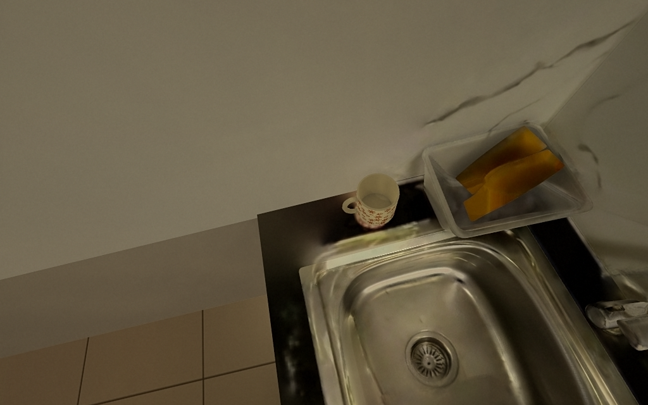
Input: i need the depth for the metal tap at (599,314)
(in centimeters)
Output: 42.5
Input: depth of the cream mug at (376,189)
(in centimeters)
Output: 59.1
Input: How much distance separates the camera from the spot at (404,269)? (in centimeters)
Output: 63.1
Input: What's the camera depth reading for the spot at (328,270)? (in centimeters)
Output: 55.2
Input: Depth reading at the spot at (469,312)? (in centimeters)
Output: 65.4
